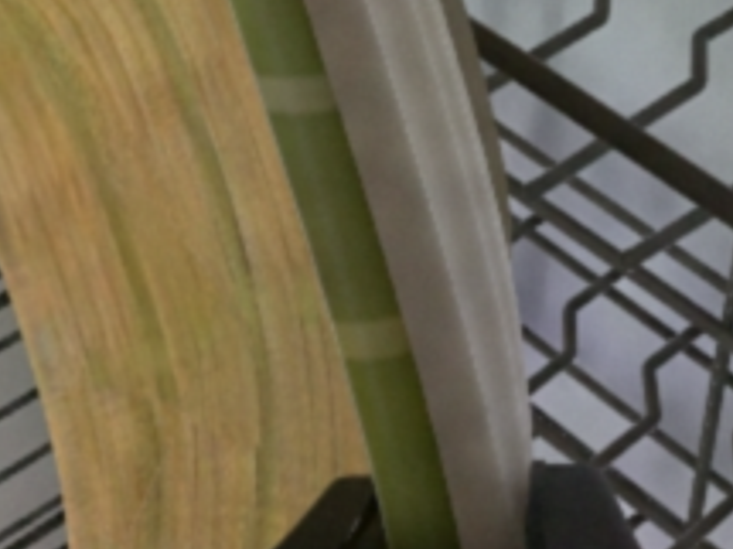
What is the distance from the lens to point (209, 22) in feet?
0.745

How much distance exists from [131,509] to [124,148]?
0.196 feet

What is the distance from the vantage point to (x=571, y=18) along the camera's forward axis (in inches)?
20.56

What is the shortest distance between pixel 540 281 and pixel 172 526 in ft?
1.095

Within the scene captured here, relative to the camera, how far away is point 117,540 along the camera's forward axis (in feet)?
0.987

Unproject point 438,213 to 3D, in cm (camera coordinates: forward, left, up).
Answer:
(12.3, -0.5, 0.4)

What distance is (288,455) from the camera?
23.2cm

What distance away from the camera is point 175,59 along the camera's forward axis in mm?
244

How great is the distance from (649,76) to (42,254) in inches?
9.61

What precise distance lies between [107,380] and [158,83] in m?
0.063

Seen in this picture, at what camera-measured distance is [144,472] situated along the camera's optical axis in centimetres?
29.0

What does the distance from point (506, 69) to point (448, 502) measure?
0.165m

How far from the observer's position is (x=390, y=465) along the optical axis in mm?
117

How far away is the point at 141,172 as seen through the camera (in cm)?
26.8

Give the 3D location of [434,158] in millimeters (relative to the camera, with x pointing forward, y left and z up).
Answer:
(126, -5, 8)

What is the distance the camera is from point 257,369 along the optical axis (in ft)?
0.799

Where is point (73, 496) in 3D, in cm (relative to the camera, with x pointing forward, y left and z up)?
(31.1, 4.7, -3.6)
